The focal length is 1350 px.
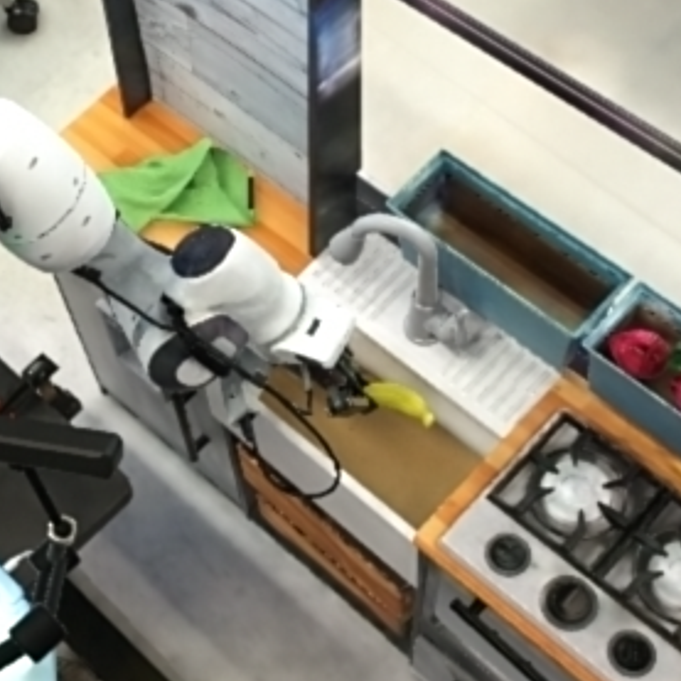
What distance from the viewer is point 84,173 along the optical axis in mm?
1224

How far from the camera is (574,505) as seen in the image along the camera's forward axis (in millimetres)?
1511

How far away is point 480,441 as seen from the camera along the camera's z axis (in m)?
1.632

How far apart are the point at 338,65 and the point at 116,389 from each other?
34.72 inches

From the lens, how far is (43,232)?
1201 millimetres

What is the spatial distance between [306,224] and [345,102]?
0.258m

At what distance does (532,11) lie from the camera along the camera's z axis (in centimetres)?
260.1

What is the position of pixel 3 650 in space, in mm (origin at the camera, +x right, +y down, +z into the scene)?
(-297, 274, 1166)

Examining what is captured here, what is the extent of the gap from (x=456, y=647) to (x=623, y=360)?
0.521 metres

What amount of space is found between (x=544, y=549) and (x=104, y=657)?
80.4 cm

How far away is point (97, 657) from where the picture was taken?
200.0cm

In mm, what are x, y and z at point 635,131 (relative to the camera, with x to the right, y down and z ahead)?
(241, -173, 1152)

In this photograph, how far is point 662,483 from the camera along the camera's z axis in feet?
4.975

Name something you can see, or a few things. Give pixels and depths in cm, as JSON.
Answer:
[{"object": "teal box", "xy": [512, 293], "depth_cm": 147.1}]

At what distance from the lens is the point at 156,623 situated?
205.7 cm
